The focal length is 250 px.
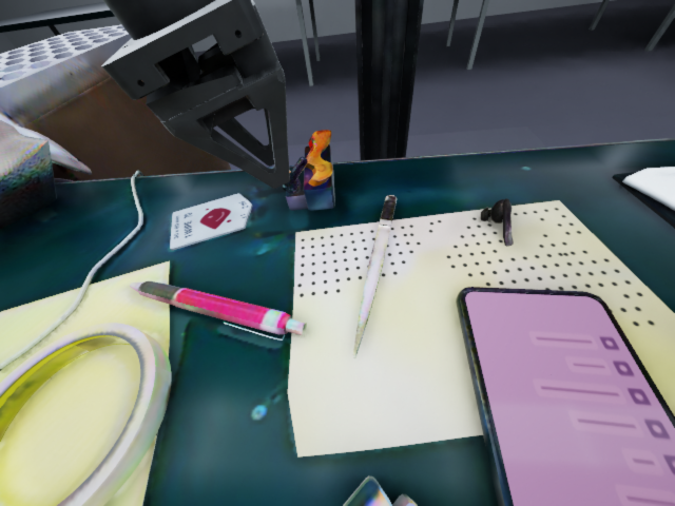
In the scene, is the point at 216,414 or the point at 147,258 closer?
the point at 216,414

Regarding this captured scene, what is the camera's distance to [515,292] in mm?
146

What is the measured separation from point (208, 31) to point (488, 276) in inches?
7.54

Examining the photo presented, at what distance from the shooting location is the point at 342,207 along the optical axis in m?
0.226

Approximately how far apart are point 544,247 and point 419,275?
90 mm

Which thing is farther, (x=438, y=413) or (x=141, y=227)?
(x=141, y=227)

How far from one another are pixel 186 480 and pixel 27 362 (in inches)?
4.62

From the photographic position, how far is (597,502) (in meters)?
0.092

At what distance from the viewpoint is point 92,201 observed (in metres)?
0.272

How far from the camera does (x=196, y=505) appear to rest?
110mm

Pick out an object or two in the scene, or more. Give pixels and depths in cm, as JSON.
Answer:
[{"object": "white packet", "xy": [194, 221], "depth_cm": 22.8}, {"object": "white cord", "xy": [23, 351], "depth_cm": 16.0}, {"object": "dark blue block", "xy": [319, 169], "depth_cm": 20.8}, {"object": "tweezers", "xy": [370, 283], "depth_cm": 16.3}, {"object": "pink marker pen", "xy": [178, 297], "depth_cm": 16.4}]

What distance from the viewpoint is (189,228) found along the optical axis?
0.223 metres

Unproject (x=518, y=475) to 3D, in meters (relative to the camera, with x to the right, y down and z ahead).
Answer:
(0.071, 0.087, 0.099)

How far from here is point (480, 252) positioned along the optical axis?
176 mm

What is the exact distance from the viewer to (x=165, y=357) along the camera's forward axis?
14.6 cm

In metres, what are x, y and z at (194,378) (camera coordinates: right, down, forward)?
(-0.082, 0.072, 0.144)

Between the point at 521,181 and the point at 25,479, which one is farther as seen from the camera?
the point at 521,181

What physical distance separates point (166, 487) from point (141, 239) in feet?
0.617
